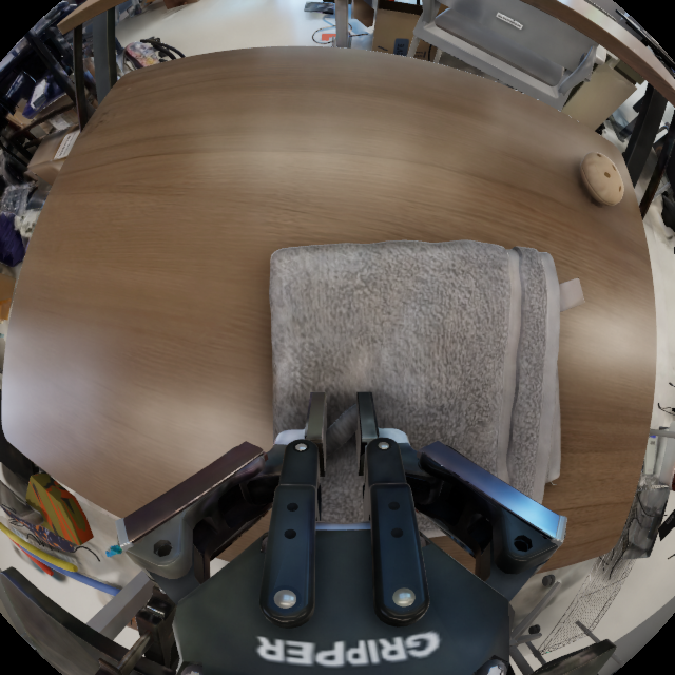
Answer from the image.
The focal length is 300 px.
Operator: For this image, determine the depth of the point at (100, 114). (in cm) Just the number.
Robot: 19.6
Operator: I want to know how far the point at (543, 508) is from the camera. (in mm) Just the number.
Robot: 64
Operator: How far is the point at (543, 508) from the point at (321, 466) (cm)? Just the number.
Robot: 8.4
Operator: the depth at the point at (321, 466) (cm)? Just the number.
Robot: 11.3
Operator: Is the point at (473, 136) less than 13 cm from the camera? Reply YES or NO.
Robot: NO.
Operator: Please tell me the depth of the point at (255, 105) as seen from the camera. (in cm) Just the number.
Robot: 18.9
